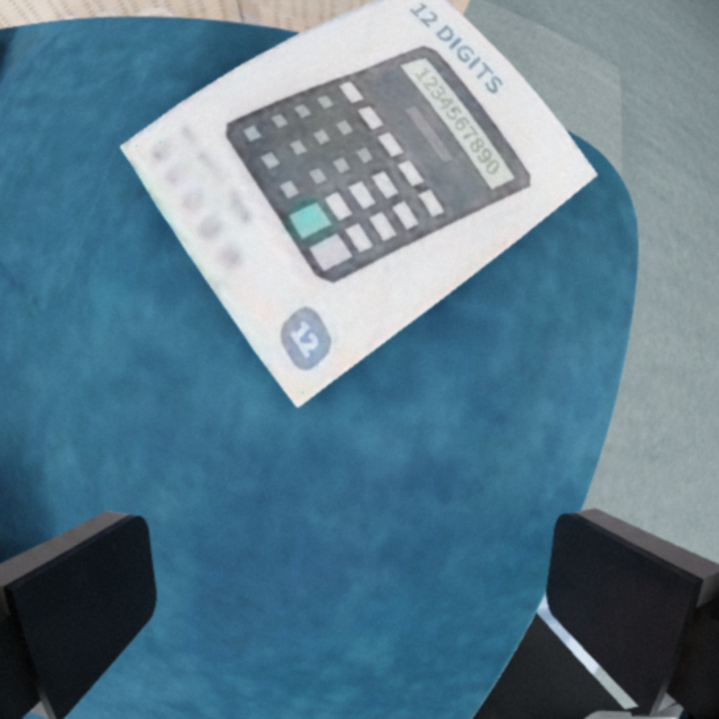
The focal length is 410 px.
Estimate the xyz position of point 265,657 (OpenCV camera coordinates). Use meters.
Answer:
(-0.045, 0.150, 0.166)

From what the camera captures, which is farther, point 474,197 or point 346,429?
point 346,429

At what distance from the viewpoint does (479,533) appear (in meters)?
0.17

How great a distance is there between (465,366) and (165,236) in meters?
0.14

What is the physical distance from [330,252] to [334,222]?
0.01m

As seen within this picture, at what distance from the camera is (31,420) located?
0.15 meters

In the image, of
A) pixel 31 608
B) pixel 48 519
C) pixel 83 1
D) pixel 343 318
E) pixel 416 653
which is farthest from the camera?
pixel 83 1

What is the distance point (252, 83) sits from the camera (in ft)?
0.42

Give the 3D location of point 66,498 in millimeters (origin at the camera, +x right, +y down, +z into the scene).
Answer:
(-138, 69, 154)

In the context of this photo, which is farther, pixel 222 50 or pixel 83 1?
pixel 83 1

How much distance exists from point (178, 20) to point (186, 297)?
0.16 m

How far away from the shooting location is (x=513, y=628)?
0.18 meters

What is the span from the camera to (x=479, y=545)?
0.17 metres

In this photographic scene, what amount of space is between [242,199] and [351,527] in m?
0.14

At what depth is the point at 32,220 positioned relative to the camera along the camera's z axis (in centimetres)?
15.0

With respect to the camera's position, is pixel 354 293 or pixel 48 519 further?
pixel 48 519

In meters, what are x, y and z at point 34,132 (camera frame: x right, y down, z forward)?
(-0.174, -0.120, 0.148)

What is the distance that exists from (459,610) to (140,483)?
16.2cm

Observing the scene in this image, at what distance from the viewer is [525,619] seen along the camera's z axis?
0.589 ft

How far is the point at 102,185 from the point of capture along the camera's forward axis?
6.06 inches

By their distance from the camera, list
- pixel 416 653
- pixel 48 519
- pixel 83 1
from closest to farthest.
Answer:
pixel 48 519, pixel 416 653, pixel 83 1

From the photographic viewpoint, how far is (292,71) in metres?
0.13

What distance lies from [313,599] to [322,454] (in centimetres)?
7.2
